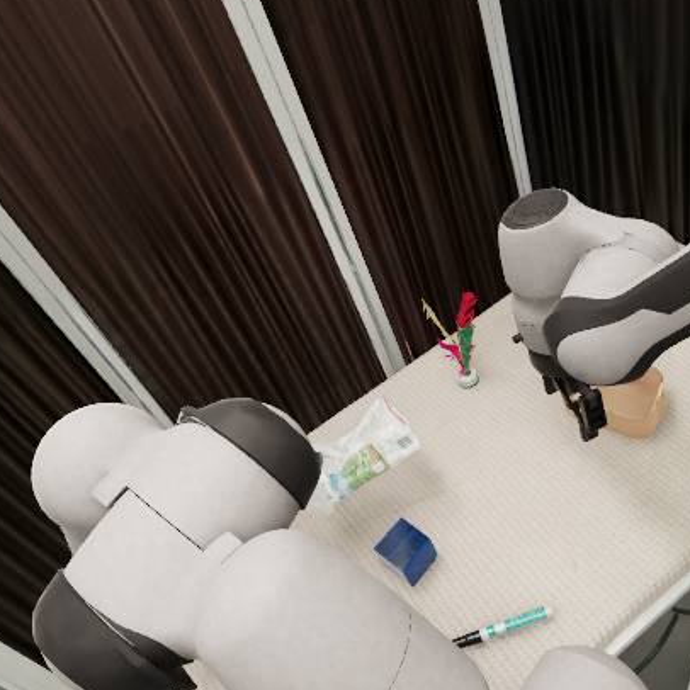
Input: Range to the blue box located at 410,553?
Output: 976 mm
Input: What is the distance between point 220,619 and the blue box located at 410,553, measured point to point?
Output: 623 mm
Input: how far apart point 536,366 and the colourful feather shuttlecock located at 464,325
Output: 395 mm
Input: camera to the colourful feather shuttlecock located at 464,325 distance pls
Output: 1167 mm
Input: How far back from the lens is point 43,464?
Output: 509 mm
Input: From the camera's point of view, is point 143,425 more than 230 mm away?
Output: yes
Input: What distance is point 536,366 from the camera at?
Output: 777 mm
